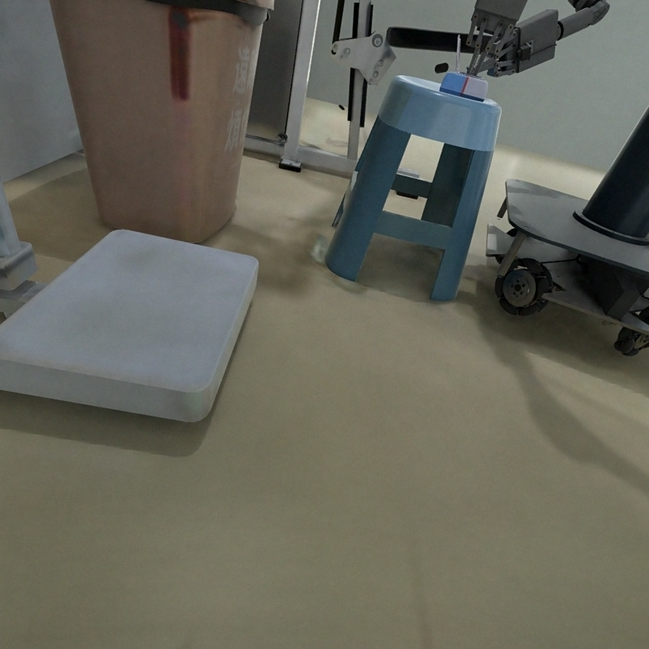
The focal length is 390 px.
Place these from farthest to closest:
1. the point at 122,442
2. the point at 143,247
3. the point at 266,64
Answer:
the point at 266,64 → the point at 143,247 → the point at 122,442

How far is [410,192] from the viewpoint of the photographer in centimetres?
127.0

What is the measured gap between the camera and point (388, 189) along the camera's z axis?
91.1 cm

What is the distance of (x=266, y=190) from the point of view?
1.422 m

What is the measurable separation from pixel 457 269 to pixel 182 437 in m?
0.764

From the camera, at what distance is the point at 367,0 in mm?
1374

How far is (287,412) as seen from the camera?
64.7 cm

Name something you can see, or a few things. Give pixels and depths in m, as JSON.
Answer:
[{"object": "blue plastic stool", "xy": [434, 116], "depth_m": 0.829}, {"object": "white scale platform", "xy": [118, 301], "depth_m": 0.629}]

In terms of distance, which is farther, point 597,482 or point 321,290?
point 321,290

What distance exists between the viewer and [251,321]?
0.815 m

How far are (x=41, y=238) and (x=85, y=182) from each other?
1.197ft

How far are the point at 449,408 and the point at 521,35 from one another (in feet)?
2.799

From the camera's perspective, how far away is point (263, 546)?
0.478 meters

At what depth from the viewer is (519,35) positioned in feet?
2.938

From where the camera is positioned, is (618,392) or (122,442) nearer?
(122,442)

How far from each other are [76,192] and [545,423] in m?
1.296

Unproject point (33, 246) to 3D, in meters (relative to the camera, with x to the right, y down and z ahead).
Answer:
(-0.638, -0.172, 0.864)

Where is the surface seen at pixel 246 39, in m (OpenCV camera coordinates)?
(-0.167, -0.609, 0.843)
